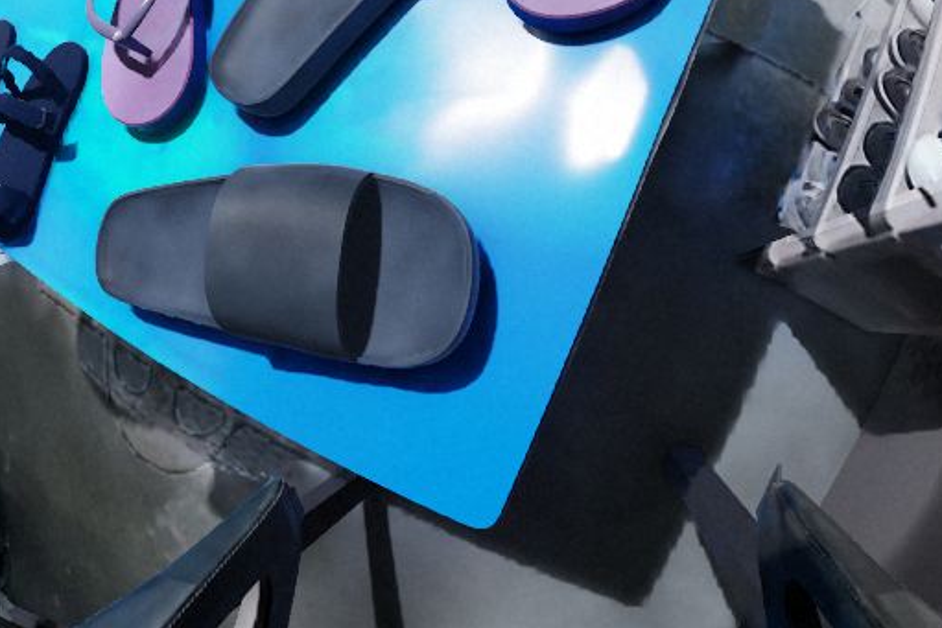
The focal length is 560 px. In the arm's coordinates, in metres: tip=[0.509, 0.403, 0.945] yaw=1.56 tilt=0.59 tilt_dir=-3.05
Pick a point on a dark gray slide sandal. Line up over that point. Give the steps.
Dark gray slide sandal: pixel (317, 256)
Going straight down, the gripper lands at: (574, 334)
Offset right in the picture ≈ -0.111 m
Offset up in the picture ≈ 0.061 m
Picture right, in the arm's axes = (cos(yaw), sin(yaw)) = (cos(1.56), sin(1.56)) = (0.011, 1.000)
Picture up, in the arm's axes = (-sin(yaw), cos(yaw)) = (-1.000, 0.011)
Move = offset right × picture right + offset up × picture up = -0.111 × (0.011, 1.000) + 0.061 × (-1.000, 0.011) = (-0.062, -0.110) m
New position = tip + move = (0.509, 0.403) + (-0.062, -0.110) = (0.447, 0.293) m
Distance to move = √((-0.062)² + (-0.110)²) = 0.126 m
Lined up before the move (within 0.02 m)? 0.126 ≥ 0.02, so no
